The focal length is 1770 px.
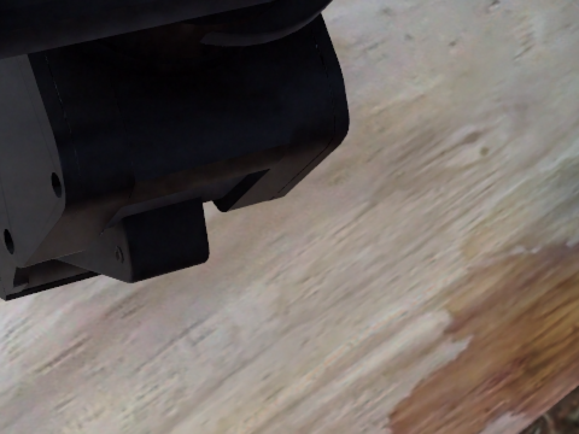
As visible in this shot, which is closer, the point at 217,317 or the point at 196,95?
the point at 196,95

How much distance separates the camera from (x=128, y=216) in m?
0.314

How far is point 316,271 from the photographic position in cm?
49.0

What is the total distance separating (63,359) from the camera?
0.474 m

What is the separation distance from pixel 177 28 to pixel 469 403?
23.9cm

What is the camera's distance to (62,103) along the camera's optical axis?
28.1cm

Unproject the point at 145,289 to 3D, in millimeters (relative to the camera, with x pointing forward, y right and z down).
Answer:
(482, -39, 20)

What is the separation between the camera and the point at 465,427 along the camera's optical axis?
485mm

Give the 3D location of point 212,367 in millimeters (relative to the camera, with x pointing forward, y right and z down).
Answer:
(479, -21, 41)

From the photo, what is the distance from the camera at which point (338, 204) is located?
0.496 meters

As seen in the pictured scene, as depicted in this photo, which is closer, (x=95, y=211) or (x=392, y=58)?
(x=95, y=211)

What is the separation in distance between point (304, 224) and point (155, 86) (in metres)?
0.208

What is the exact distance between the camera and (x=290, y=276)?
1.603 feet

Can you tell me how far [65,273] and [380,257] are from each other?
0.460 feet

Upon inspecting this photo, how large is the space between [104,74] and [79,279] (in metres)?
0.102

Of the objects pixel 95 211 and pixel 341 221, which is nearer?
pixel 95 211

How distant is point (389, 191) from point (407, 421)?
6.5 centimetres

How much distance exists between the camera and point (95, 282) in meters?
0.480

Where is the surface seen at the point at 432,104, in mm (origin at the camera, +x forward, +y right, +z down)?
(507, 41, -32)

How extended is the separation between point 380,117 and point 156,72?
8.75 inches

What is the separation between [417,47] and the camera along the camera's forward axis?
1.675ft
